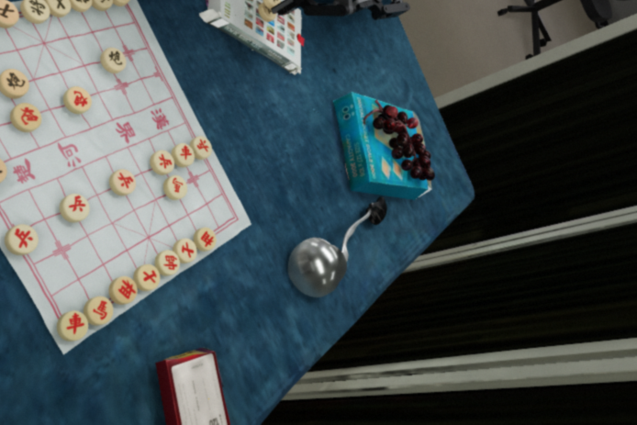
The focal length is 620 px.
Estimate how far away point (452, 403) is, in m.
0.64
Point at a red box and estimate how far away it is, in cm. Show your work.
Location: (191, 375)
Opposite edges: (161, 395), (222, 384)
Span in pixels = sqrt((222 - 161)**2 + (395 - 384)**2) = 62 px
Actual span ~ 6.2 cm
Distance = focal length * actual span / span in pixels = 620 * 6.2 / 62 = 62.0 cm
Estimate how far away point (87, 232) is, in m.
0.56
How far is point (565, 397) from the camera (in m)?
0.56
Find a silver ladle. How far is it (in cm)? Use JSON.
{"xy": [314, 261], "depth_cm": 73.1}
